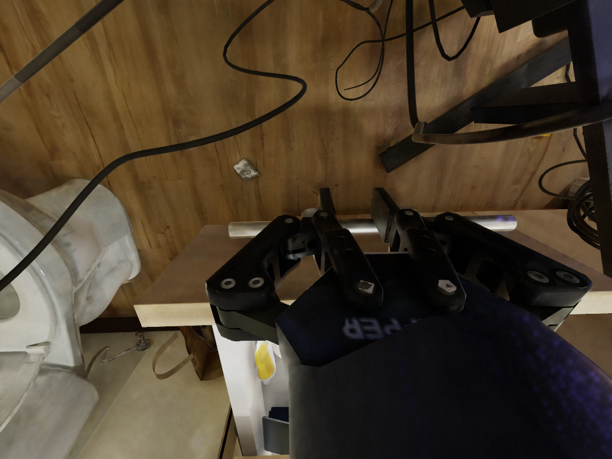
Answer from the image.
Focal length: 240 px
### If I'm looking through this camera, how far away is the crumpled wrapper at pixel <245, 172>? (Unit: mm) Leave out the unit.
887

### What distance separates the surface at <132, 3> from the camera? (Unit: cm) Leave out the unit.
68.4

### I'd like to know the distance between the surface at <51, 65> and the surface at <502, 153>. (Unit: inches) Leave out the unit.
59.9

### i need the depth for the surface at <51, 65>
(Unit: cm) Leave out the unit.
74.0

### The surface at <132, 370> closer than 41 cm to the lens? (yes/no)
no

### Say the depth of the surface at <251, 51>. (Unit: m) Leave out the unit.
0.737

